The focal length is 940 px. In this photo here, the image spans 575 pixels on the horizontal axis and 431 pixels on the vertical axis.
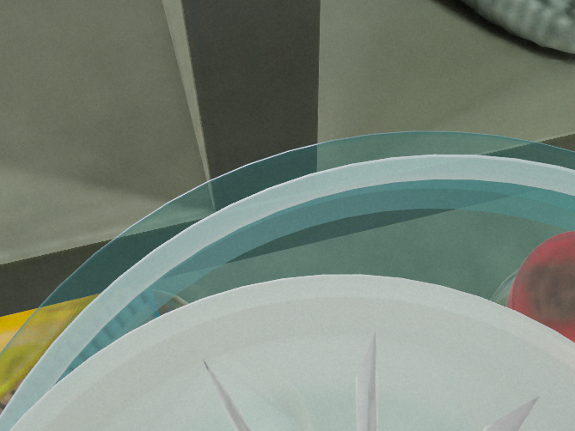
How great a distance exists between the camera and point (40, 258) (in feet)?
0.474

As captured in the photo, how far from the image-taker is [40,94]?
159 millimetres

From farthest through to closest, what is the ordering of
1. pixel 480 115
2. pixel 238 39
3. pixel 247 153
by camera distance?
pixel 480 115
pixel 247 153
pixel 238 39

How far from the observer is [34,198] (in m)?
0.149

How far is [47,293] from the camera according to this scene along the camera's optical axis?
15.4 cm

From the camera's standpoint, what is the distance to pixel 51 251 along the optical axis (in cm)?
14.4

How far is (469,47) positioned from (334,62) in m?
0.024

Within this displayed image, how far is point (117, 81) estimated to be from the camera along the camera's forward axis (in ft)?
0.527

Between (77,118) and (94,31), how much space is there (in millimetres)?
19

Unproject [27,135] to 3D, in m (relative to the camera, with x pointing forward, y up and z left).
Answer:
(0.155, 0.013, 0.043)

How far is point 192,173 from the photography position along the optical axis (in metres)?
0.151

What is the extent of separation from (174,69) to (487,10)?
55mm

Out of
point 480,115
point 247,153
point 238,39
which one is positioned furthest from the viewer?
point 480,115

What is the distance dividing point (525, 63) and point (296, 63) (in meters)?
0.057

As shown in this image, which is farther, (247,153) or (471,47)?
(471,47)

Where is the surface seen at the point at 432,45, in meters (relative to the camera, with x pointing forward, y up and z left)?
(0.164, 0.030, -0.025)

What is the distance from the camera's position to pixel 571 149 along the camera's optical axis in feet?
0.518

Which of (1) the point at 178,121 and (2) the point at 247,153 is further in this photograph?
(1) the point at 178,121

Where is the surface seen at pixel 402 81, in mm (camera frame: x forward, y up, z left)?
(160, 23, -20)

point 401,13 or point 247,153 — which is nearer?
point 247,153

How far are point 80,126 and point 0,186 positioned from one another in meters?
0.016

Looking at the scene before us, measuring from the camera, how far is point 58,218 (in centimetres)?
14.7
